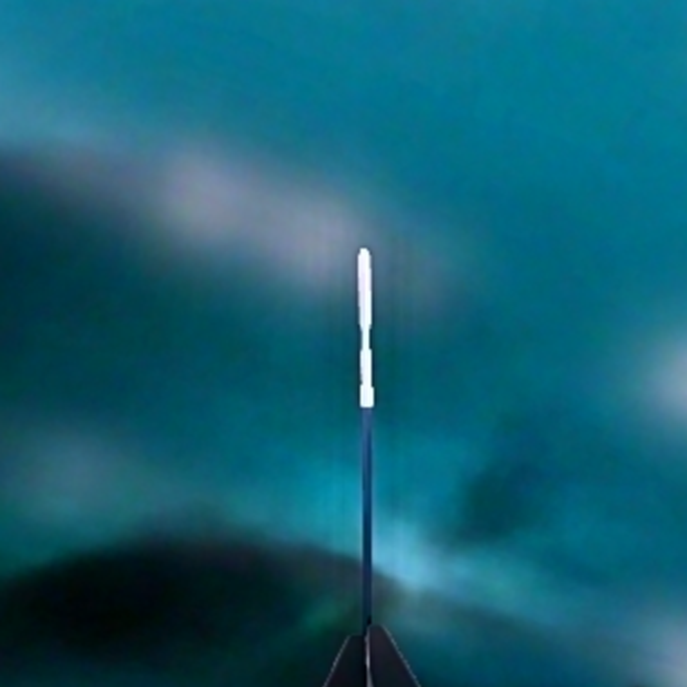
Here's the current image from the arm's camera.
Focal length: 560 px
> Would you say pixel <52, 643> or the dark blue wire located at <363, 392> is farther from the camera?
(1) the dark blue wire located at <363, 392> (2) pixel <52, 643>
2
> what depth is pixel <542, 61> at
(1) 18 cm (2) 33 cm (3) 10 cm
3
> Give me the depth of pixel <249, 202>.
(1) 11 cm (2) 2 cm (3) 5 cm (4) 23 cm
1
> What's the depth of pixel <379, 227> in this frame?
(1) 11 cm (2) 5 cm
1
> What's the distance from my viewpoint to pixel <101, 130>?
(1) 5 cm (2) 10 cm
2
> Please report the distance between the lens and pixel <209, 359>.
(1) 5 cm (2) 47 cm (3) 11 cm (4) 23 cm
3
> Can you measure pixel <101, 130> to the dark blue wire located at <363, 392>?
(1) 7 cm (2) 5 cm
1
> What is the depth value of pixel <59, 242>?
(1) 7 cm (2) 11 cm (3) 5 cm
2
